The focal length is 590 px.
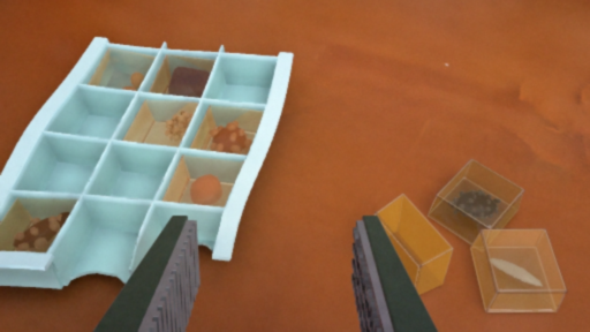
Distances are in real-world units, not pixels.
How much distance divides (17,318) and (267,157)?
0.428 feet

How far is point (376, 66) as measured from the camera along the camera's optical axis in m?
0.34

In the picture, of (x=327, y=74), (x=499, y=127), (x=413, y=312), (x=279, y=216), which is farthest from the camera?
(x=327, y=74)

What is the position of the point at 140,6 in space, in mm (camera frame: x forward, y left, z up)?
(379, 99, 102)

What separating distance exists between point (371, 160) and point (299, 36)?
0.11 metres

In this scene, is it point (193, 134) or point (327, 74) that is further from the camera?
point (327, 74)

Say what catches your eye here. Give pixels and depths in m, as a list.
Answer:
- light blue tray [100, 236]: 0.256 m
- transparent block [530, 283]: 0.231 m

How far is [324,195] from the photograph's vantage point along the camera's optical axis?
27.9 cm

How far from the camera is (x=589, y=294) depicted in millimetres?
245

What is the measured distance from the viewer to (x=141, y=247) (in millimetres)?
233

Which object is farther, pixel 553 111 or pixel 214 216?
pixel 553 111

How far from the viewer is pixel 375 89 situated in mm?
328

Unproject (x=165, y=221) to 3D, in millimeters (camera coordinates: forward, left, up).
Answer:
(251, 55, -24)

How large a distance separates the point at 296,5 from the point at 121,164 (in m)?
0.17

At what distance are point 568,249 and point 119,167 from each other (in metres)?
0.21

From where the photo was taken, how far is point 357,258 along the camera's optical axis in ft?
0.56

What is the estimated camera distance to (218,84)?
311mm

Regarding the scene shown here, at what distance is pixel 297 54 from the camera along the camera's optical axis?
0.35m
